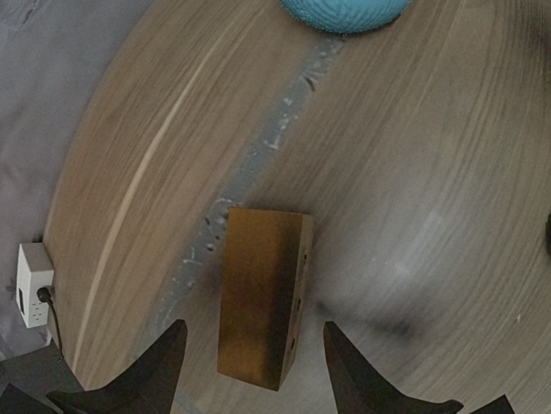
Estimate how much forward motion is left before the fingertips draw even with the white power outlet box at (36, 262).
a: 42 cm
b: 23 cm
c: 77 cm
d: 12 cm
d
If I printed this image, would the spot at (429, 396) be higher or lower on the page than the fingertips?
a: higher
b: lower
b
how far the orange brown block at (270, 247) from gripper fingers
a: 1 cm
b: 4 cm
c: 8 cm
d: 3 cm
b
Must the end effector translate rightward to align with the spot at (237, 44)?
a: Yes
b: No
b
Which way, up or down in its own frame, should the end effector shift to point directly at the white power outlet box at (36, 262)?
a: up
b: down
b
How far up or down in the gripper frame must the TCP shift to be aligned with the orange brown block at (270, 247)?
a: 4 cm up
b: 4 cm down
a
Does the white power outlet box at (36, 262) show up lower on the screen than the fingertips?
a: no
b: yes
a
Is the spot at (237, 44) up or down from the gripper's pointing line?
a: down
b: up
b
